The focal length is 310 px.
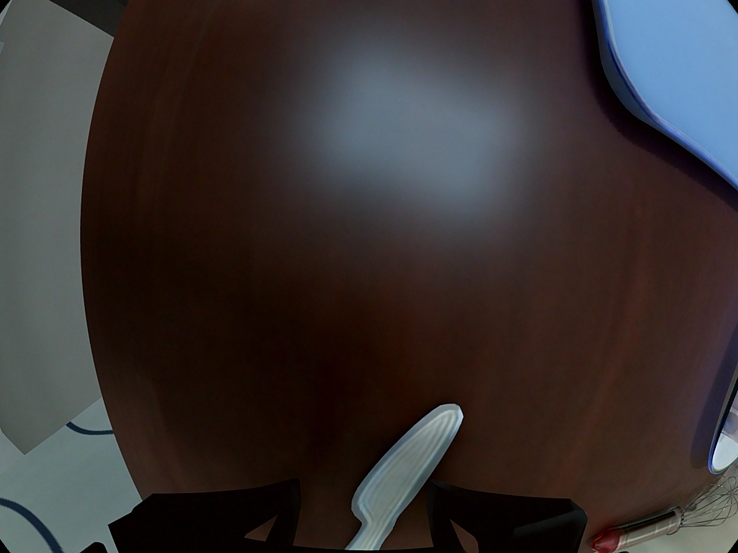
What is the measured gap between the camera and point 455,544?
79mm

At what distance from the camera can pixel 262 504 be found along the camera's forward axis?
0.070m

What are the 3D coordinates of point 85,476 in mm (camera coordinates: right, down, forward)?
(-283, 200, 172)

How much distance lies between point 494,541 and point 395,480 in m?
0.077

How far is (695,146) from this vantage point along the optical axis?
71 millimetres

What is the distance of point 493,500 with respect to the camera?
0.206 feet

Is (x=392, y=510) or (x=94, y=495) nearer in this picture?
(x=392, y=510)

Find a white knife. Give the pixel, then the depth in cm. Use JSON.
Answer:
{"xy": [399, 482], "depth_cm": 11.6}

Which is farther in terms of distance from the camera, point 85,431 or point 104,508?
point 85,431

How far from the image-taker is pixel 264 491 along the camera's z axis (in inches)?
3.07

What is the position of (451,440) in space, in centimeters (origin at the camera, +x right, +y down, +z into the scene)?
(3.3, 6.6, 11.1)

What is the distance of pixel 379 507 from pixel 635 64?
0.775 feet

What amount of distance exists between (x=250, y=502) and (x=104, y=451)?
1.090 feet

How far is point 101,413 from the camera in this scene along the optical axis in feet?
0.949

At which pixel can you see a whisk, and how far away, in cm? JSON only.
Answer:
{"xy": [602, 539], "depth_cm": 12.6}

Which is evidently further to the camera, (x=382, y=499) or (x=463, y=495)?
(x=382, y=499)

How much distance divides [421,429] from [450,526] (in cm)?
4.2

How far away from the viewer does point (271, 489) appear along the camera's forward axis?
0.081m

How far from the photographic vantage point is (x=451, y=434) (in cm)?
11.0
